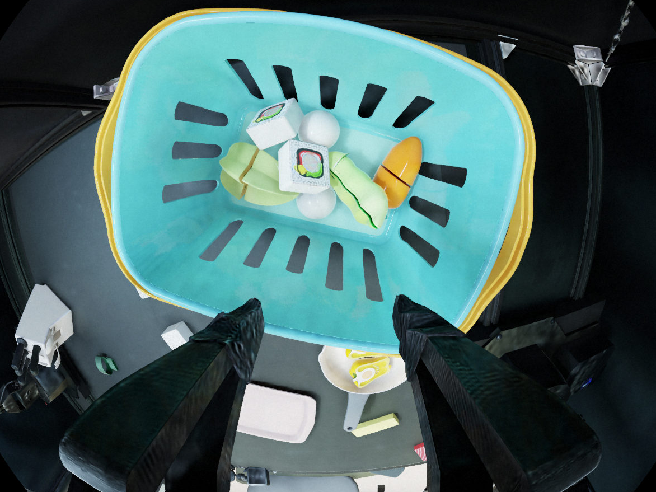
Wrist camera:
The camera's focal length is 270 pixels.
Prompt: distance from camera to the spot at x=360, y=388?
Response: 31.3 centimetres

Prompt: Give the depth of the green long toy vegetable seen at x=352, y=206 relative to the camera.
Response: 21.7 centimetres

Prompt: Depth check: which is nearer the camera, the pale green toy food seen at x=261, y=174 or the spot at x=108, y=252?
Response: the pale green toy food seen at x=261, y=174

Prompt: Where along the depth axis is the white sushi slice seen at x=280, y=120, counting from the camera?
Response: 18.5 centimetres

